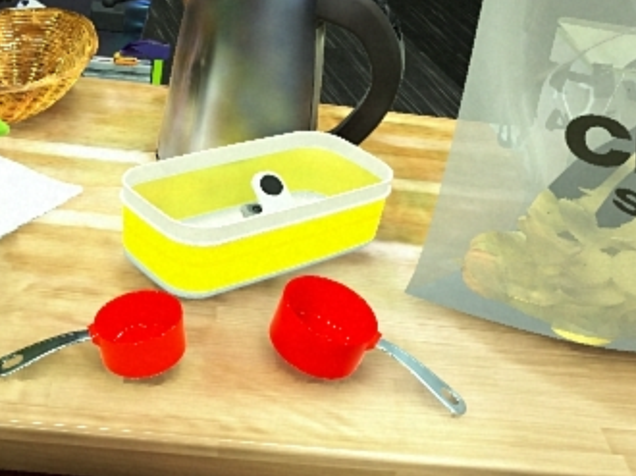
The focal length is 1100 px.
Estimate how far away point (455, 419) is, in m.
0.766
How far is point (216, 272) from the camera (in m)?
0.844
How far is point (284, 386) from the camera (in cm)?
77.3
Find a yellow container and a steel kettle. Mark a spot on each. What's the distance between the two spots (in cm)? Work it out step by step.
Yellow container: at (351, 187), depth ~ 100.2 cm
Steel kettle: at (241, 47), depth ~ 97.2 cm
Gap across the image ~ 16.0 cm
Depth gap = 100.2 - 97.2 = 3.0 cm
Straight-line distance = sqrt(gap across the image**2 + depth gap**2) = sqrt(16.0**2 + 3.0**2) = 16.3 cm
